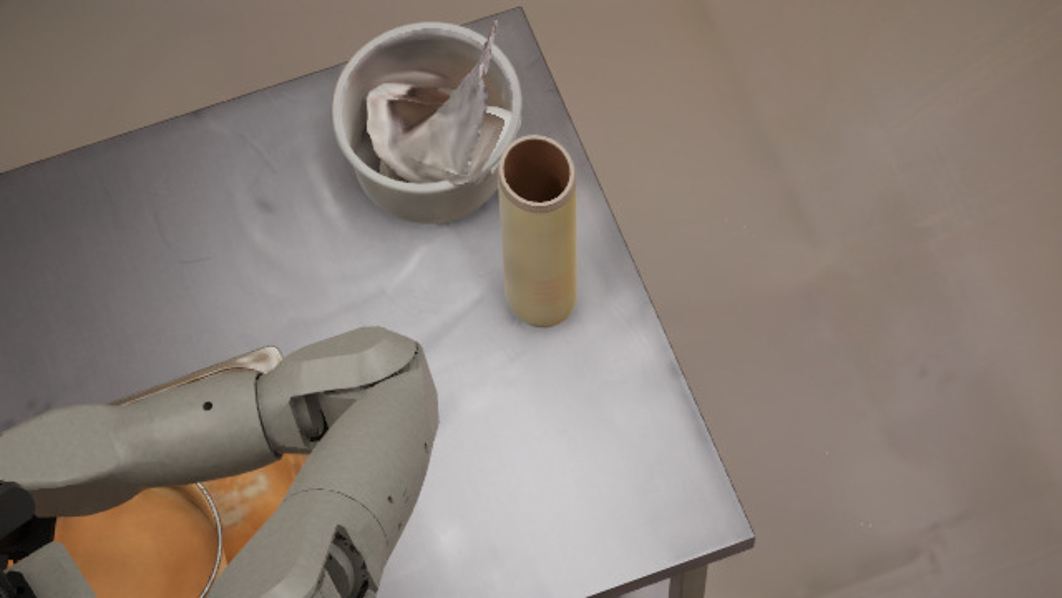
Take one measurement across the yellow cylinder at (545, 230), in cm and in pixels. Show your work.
Actual size ≈ 8.8 cm
Edge pixels: (501, 232), (577, 229)
Size in the image = √((577 − 501)² + (232 − 229)²) = 76 px
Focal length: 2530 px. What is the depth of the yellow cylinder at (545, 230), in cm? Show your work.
Distance from the camera = focal length × actual size / size in the image = 2530 × 8.8 / 76 = 292.9 cm
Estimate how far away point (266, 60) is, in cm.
425.3
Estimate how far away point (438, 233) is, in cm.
315.0
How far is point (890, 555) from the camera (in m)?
3.835
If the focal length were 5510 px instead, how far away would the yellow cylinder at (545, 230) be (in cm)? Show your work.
Distance from the camera = focal length × actual size / size in the image = 5510 × 8.8 / 76 = 638.0 cm
